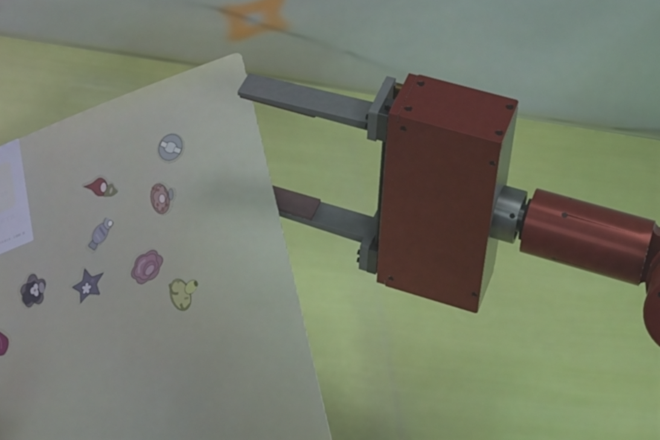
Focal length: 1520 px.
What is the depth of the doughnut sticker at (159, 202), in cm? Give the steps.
Actual span ≈ 2.2 cm
Edge pixels: (156, 212), (166, 184)
Span in pixels = sqrt((166 - 156)^2 + (212 - 184)^2) = 30 px
Distance from the camera = focal length * actual span / span in pixels = 1520 * 2.2 / 30 = 111.5 cm
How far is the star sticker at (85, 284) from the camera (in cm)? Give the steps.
Actual span ≈ 2.4 cm
Edge pixels: (82, 302), (88, 270)
Span in pixels = sqrt((88 - 82)^2 + (302 - 270)^2) = 33 px
Distance from the camera = focal length * actual span / span in pixels = 1520 * 2.4 / 33 = 110.5 cm
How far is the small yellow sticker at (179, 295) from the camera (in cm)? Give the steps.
Actual span ≈ 2.5 cm
Edge pixels: (178, 311), (182, 277)
Span in pixels = sqrt((182 - 178)^2 + (311 - 277)^2) = 34 px
Distance from the camera = focal length * actual span / span in pixels = 1520 * 2.5 / 34 = 111.8 cm
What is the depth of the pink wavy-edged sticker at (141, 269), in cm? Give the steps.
Actual span ≈ 2.7 cm
Edge pixels: (131, 280), (159, 252)
Span in pixels = sqrt((159 - 131)^2 + (280 - 252)^2) = 40 px
Distance from the camera = focal length * actual span / span in pixels = 1520 * 2.7 / 40 = 102.6 cm
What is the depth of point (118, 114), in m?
1.149
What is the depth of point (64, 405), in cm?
104.8
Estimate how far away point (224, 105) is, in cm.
112.0
